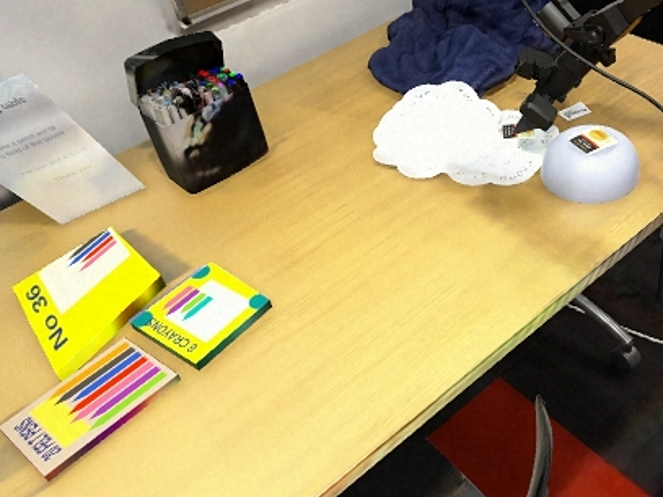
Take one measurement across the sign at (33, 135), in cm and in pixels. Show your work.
True size ≈ 16.9 cm
Edges: (1, 184), (55, 103)
Size in the image = sqrt((55 - 1)^2 + (184 - 103)^2) = 97 px
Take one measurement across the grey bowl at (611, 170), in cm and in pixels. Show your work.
True size ≈ 16.5 cm
Edges: (540, 164), (640, 164)
Size in the image = 640 - 540 = 100 px
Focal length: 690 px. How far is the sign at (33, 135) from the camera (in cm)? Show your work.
Depth = focal length * true size / size in the image = 690 * 16.9 / 97 = 120.2 cm
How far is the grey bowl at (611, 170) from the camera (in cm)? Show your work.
Depth = focal length * true size / size in the image = 690 * 16.5 / 100 = 113.8 cm
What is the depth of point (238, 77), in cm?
127.1
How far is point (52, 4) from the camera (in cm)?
126.3
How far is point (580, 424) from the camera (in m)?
1.703
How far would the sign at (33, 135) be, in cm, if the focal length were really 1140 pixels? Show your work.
Depth = focal length * true size / size in the image = 1140 * 16.9 / 97 = 198.6 cm
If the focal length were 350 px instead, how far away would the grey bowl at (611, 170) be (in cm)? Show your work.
Depth = focal length * true size / size in the image = 350 * 16.5 / 100 = 57.8 cm
